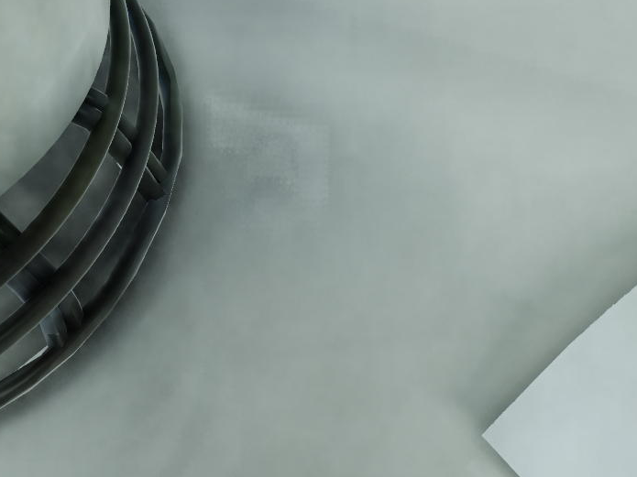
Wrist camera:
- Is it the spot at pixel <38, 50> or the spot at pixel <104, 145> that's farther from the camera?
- the spot at pixel <104, 145>
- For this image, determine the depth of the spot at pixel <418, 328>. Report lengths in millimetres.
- 217mm
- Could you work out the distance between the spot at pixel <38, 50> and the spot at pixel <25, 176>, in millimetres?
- 75mm
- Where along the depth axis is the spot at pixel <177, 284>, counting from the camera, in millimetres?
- 223mm
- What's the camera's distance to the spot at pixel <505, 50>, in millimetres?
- 253mm
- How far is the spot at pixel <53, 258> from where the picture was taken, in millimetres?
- 227mm
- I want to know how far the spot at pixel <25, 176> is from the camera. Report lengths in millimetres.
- 237mm
